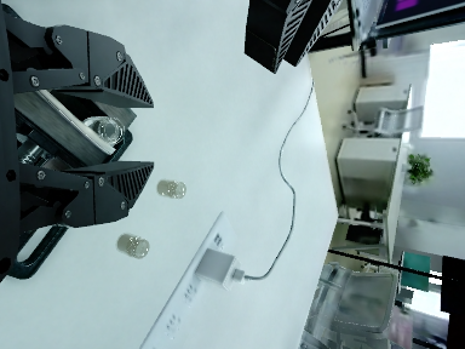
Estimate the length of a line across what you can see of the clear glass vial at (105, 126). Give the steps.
Actual size ≈ 1.8 cm
Opposite edges: (98, 135), (114, 117)
Size in pixels = √((114 - 98)² + (135 - 117)²) = 24 px
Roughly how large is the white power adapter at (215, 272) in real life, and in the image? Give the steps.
Actual size ≈ 4.4 cm
Opposite edges: (211, 284), (224, 252)
Size in pixels = √((224 - 211)² + (284 - 252)²) = 35 px
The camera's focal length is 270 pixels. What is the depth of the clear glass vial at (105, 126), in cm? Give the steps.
Distance = focal length · actual size / size in pixels = 270 · 1.8 / 24 = 20.2 cm
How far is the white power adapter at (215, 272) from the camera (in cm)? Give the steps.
Distance = focal length · actual size / size in pixels = 270 · 4.4 / 35 = 33.9 cm
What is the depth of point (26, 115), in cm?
16.7
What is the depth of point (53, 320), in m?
0.235
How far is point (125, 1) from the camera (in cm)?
26.1
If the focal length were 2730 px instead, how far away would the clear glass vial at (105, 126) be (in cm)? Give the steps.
Distance = focal length · actual size / size in pixels = 2730 · 1.8 / 24 = 204.8 cm
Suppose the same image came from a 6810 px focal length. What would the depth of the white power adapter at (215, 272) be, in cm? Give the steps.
Distance = focal length · actual size / size in pixels = 6810 · 4.4 / 35 = 856.1 cm
